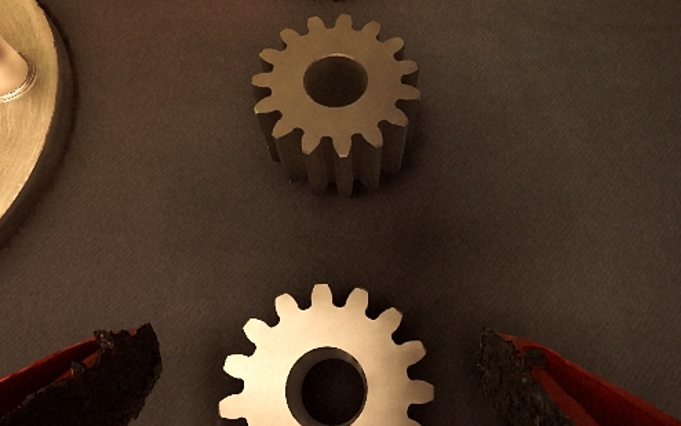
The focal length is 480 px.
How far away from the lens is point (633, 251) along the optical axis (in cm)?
12.6

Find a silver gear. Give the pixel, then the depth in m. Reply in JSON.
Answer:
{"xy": [312, 108], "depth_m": 0.116}

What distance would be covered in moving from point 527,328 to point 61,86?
14.7cm

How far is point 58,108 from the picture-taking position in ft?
0.462

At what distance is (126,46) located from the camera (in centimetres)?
15.6

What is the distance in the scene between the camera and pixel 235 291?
0.413 ft

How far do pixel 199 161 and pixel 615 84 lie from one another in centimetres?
12.7

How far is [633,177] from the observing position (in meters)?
0.134

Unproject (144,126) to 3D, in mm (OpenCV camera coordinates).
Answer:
(-59, -26, 145)

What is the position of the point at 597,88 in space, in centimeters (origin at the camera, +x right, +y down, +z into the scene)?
(7.8, -3.8, 14.5)

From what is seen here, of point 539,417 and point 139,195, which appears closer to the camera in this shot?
point 539,417

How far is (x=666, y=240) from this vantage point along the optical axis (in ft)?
0.415

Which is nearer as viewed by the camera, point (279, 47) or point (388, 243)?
point (388, 243)

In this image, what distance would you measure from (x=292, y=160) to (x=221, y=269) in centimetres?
3.5

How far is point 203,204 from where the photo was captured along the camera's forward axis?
135 millimetres

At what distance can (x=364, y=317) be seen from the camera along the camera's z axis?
9.7 cm

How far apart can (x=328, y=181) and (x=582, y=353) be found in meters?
0.079

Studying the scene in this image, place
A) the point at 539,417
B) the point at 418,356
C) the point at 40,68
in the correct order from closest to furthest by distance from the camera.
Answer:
the point at 539,417, the point at 418,356, the point at 40,68
